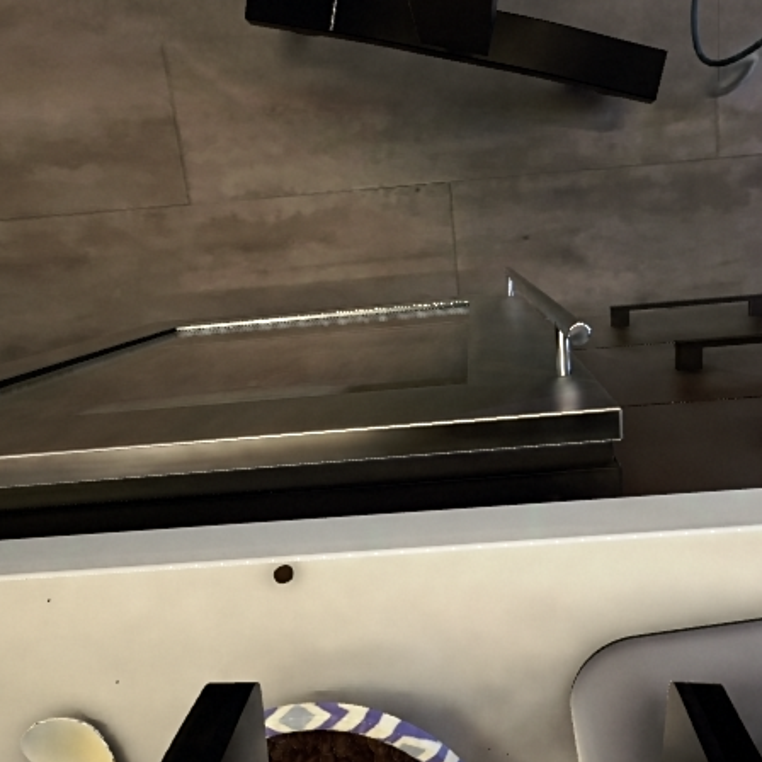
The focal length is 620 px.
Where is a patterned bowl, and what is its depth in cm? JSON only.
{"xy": [334, 711], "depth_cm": 26.0}
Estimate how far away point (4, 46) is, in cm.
103.3
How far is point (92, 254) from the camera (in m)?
1.108
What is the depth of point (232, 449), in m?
0.328
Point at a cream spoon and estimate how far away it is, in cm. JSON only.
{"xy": [70, 742], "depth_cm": 30.6}
